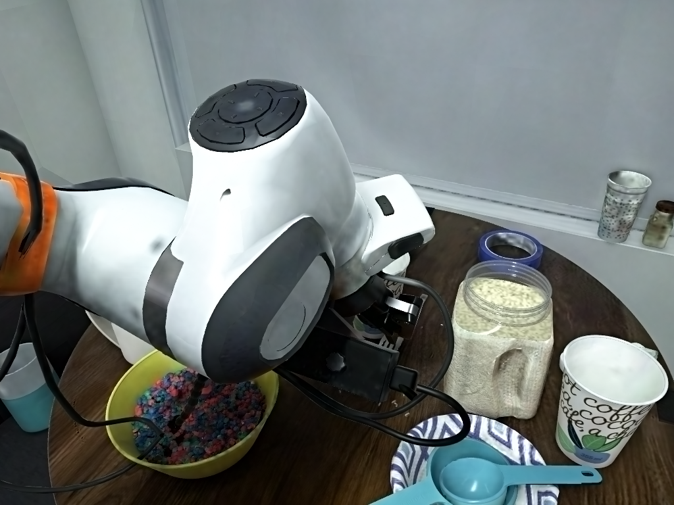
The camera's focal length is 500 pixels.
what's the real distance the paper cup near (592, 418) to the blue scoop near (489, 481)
11.3 centimetres
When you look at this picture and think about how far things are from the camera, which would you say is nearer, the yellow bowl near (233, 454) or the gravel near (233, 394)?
the yellow bowl
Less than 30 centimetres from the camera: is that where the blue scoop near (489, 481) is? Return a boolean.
false
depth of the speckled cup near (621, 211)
115.0 centimetres
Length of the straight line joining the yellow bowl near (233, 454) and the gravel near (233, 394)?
9.0 centimetres
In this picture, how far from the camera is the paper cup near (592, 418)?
46.2 centimetres
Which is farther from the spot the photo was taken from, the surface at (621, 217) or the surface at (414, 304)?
the surface at (621, 217)
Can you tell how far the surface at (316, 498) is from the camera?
49.0 centimetres
